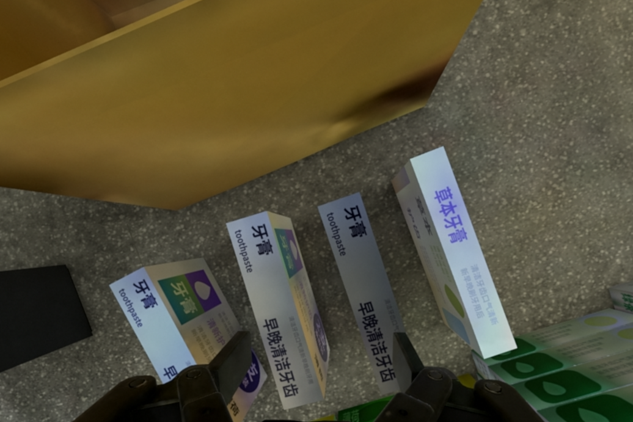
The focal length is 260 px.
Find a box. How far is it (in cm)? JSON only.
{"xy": [378, 322], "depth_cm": 29.3}
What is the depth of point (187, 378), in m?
0.100
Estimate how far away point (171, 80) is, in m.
0.187
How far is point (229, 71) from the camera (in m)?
0.196
